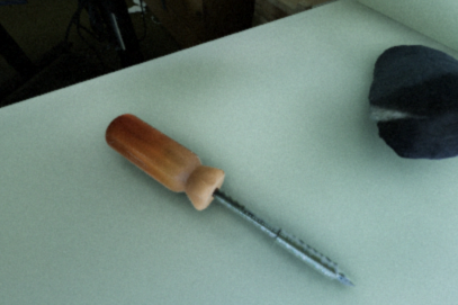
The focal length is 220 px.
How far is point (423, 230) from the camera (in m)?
0.149
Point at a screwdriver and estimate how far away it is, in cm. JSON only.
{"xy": [169, 160], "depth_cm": 14.0}
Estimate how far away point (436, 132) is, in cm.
14.8
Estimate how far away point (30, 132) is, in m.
0.184
